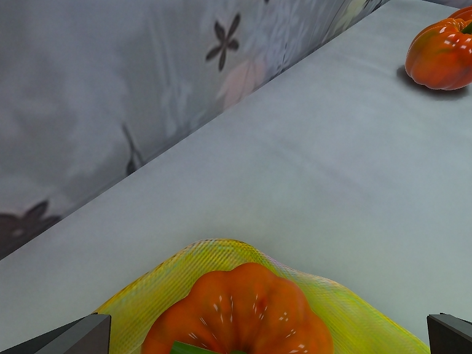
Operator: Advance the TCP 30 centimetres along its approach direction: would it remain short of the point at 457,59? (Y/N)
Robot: N.
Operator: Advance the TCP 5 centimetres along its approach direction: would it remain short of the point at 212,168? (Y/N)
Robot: Y.
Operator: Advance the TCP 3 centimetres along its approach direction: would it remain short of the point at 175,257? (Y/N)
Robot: N.
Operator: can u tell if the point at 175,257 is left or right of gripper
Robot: That's left.
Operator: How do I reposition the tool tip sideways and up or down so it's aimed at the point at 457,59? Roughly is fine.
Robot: Shift 23 centimetres right and 20 centimetres up.
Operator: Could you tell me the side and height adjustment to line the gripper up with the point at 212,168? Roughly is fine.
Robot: Move 3 centimetres left and 8 centimetres up to align with the point at 212,168.
